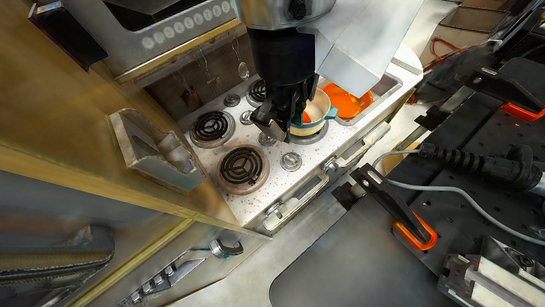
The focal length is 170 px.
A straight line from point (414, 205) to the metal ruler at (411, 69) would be 51.7 centimetres long.
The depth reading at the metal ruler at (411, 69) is 52.6 centimetres.
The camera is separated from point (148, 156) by 12.8 centimetres.
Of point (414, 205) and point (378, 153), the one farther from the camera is point (378, 153).
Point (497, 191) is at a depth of 20.9 centimetres.
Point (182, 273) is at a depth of 35.9 centimetres.
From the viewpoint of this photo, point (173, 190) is 17.2 centimetres away.
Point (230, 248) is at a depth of 36.4 centimetres.
